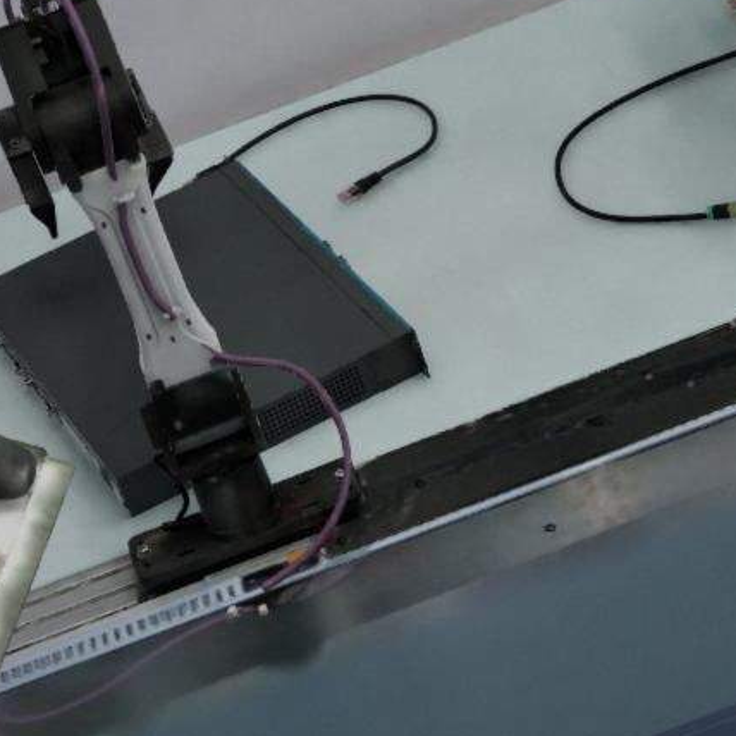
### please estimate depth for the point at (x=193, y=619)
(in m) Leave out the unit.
2.92

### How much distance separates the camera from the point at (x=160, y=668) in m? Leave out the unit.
2.88

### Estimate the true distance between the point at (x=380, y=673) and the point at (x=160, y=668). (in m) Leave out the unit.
0.20

